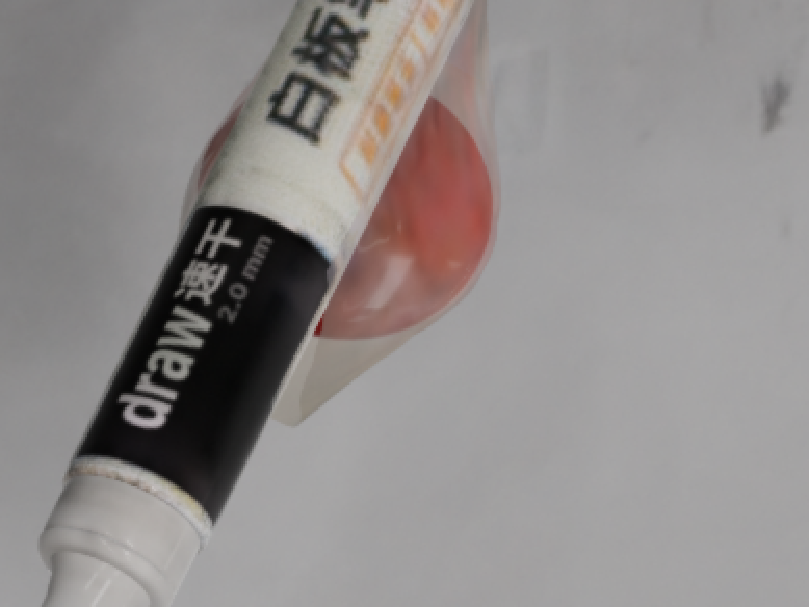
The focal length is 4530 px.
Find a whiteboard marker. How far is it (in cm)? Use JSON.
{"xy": [408, 183], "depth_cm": 42.6}
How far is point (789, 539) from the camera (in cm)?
49.0
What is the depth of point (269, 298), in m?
0.413
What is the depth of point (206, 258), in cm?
41.4
